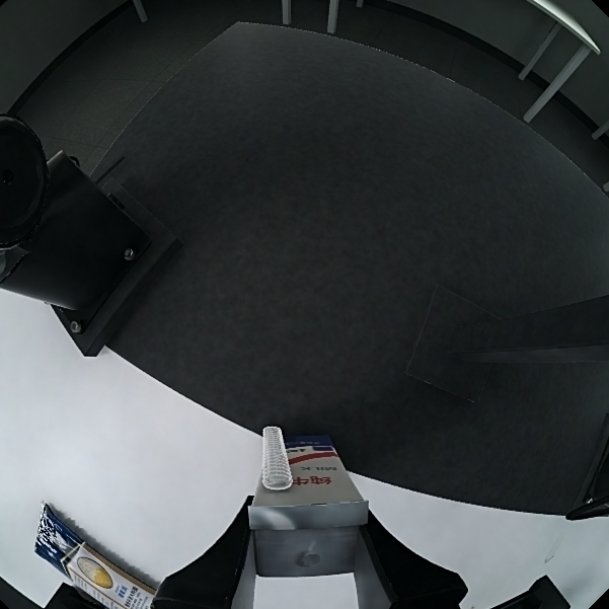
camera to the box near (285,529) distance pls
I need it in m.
0.084 m
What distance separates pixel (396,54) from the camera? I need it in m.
1.183 m
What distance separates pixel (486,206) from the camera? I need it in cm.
22.0 cm
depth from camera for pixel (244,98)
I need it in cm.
23.3 cm
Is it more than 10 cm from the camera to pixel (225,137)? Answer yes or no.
Yes
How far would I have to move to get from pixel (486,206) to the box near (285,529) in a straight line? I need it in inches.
11.1 in
